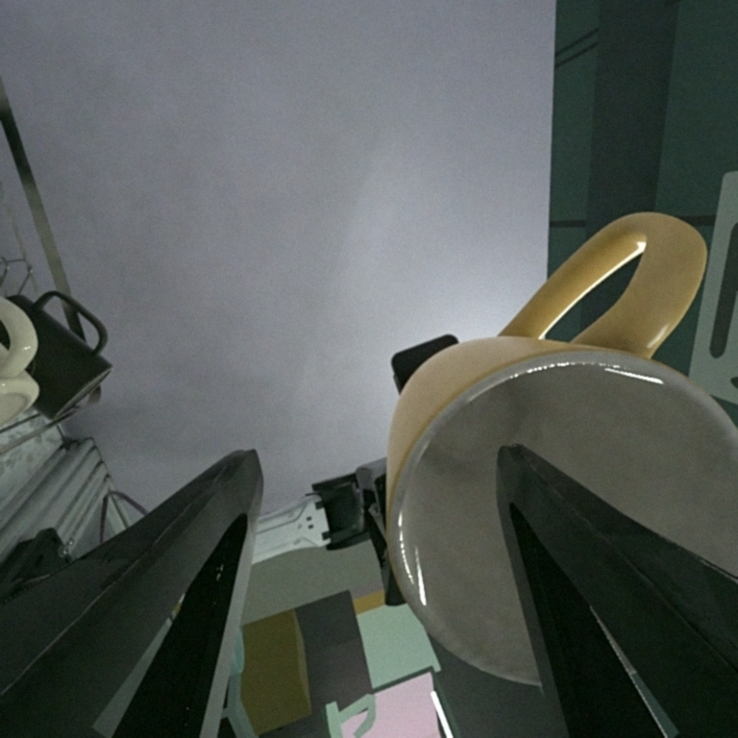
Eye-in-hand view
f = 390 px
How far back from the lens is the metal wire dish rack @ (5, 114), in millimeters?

Estimated at 440 mm.

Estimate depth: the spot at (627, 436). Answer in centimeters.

12.3 cm or so.

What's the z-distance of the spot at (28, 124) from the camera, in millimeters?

522 mm or so.

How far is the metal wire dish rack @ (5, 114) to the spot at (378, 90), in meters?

Approximately 0.486 m.

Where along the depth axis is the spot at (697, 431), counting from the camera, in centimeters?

It's about 9.1 cm away.

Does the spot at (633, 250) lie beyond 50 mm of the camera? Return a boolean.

true

